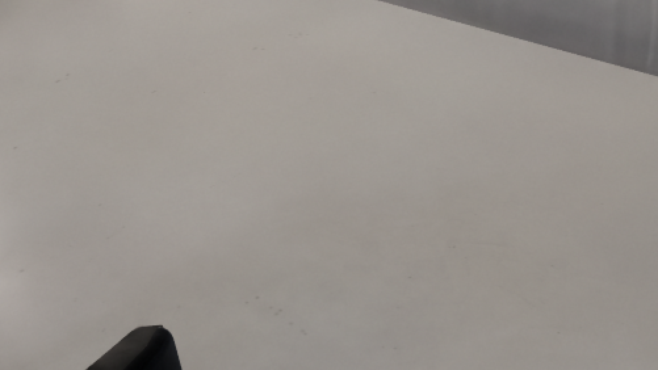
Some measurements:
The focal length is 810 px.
Prompt: What's the camera depth reading for point (206,297) (centimeters)? Just the number.
Response: 46.2

Prompt: What's the camera depth reading for point (380,59) (centimeters)? Just the number.
Response: 69.3

Prompt: What's the camera depth reading for point (210,42) (centimeters)? Just the number.
Response: 75.6

Prompt: What's the camera depth reading for point (13,88) (centimeters)? Just the number.
Response: 71.2

